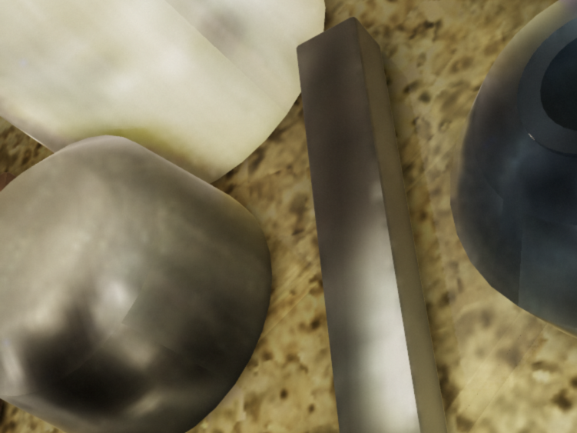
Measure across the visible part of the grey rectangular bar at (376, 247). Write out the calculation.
Actual size ≈ 3.6 cm
Edges: (319, 258), (414, 241)
Size in the image = √((414 - 319)² + (258 - 241)²) = 97 px
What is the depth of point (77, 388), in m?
0.34
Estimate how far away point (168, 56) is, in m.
0.37
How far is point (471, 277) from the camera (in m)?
0.34
